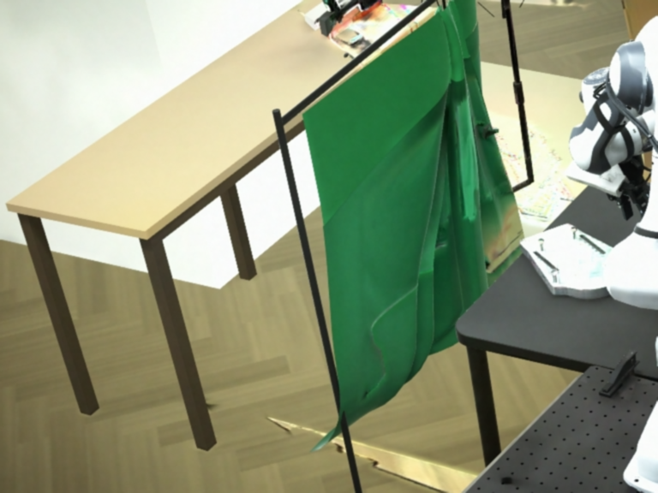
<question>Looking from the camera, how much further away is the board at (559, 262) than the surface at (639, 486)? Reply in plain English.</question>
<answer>Roughly 0.7m.</answer>
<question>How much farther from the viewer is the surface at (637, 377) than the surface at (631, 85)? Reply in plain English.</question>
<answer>My estimate is 0.4m.</answer>
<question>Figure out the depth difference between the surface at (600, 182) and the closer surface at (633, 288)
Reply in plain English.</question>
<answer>0.5m.</answer>
